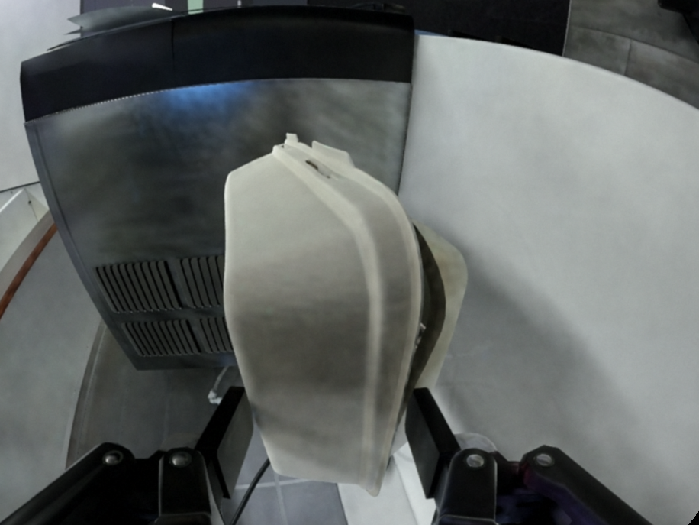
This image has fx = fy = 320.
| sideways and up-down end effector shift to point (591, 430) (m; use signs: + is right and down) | (0.16, 0.05) |
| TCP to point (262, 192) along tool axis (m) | 0.04 |
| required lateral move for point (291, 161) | left |
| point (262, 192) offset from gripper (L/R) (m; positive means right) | -0.03 |
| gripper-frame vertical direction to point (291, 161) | up |
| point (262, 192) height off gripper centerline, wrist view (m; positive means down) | -0.08 |
